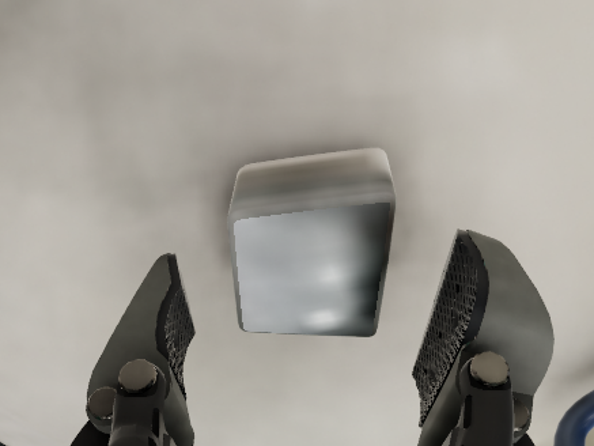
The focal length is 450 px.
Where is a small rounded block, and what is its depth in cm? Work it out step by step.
Position in the image: (283, 250)
Edges: (230, 242), (391, 242)
Size in the image = 391 − 230 = 161 px
Actual size ≈ 4.1 cm
Distance from the camera = focal length × actual size / size in the image = 450 × 4.1 / 161 = 11.5 cm
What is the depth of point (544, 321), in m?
0.079
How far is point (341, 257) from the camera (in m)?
0.117
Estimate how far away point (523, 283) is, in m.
0.084
